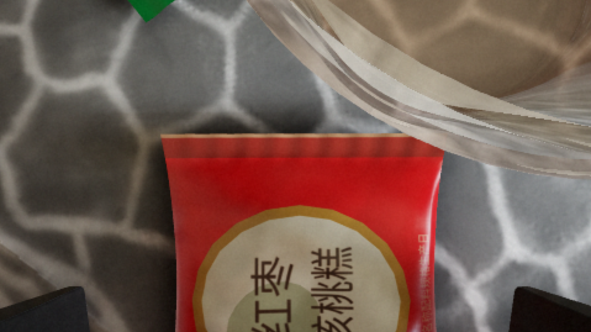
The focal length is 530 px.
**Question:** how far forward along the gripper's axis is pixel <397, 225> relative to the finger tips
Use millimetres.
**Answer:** About 9 millimetres.

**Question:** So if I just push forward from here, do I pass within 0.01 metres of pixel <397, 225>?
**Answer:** No

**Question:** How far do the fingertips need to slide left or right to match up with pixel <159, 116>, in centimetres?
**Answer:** I'd say 3.4 centimetres to the left.

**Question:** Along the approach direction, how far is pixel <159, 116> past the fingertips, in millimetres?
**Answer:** 32 millimetres in the pointing direction.

